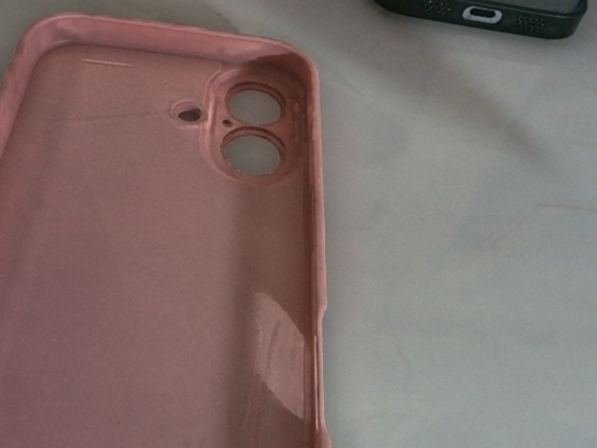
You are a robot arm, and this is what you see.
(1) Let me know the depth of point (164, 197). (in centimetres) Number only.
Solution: 16.3
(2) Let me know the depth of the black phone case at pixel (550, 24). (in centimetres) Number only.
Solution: 23.1
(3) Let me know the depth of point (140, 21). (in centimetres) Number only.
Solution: 18.7
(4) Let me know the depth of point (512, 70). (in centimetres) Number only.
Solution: 22.3
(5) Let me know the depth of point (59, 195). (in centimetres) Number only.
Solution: 15.9
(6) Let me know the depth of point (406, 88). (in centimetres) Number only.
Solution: 20.8
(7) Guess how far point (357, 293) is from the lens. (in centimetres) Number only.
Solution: 16.0
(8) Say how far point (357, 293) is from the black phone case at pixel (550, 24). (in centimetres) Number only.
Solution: 12.6
